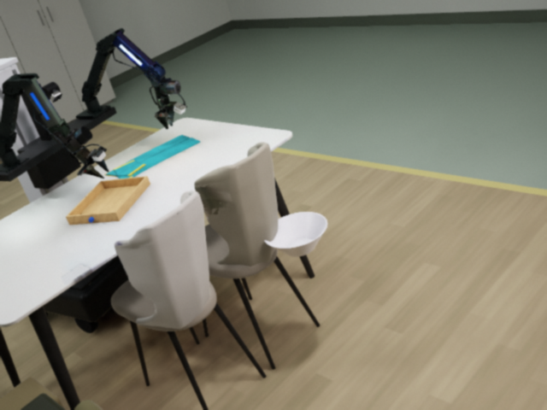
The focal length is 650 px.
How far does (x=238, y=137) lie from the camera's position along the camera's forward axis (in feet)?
9.485

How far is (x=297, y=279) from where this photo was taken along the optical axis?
3154 millimetres

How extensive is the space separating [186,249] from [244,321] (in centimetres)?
92.3

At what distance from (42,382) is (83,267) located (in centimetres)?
103.2

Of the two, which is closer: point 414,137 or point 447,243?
point 447,243

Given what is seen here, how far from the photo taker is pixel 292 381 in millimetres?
2563

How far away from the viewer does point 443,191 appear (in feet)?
11.569

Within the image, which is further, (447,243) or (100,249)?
(447,243)

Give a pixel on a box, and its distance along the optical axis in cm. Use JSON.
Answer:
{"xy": [120, 197], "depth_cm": 263.2}

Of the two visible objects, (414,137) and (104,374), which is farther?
(414,137)

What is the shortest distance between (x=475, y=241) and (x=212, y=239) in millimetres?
1252

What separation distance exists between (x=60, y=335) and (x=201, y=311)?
1241mm

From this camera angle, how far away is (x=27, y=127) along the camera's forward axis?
2989mm

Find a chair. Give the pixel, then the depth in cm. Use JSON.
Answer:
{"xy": [185, 296], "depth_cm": 222.8}

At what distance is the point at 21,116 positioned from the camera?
2.960 metres

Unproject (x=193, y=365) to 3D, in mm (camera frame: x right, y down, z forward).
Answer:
(-344, 689, 2796)

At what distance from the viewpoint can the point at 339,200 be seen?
12.232 ft

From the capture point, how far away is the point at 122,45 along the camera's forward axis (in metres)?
2.813

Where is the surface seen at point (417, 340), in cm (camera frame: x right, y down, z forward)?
(57.3, 53.9, 258.8)

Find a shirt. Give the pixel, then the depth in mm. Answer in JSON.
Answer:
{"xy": [122, 172], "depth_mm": 2836}
